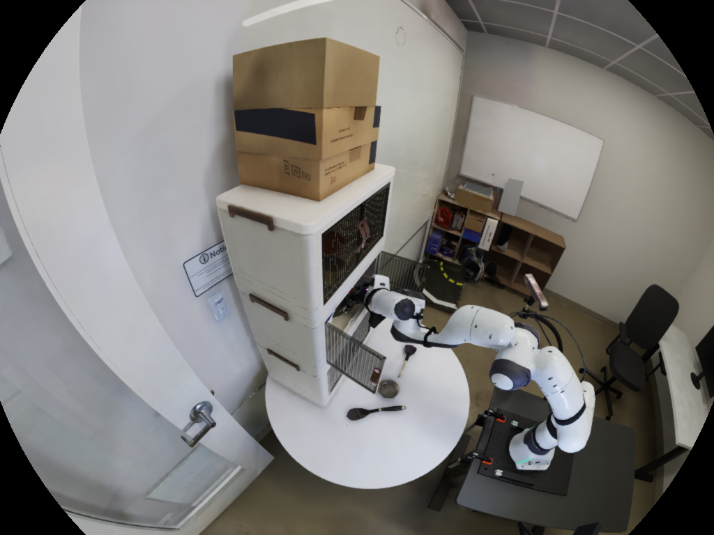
How long would a straight line from the surface at (329,1) to the stacked storage cabinet located at (343,239) be? Use m. Round it. 0.84
Am I right that the stacked storage cabinet located at (343,239) is closer to the camera than the surface at (362,24), or not? Reply YES or NO. YES
Tell me the distance from the viewpoint to the cardboard box located at (267,127). Use m. Round it. 0.48
Could you estimate how much farther the surface at (484,460) is from the camera than the surface at (147,299)? Use m. Round it. 0.19
Give the depth of the surface at (325,158) relative to the camera. Use m. Round it. 0.49
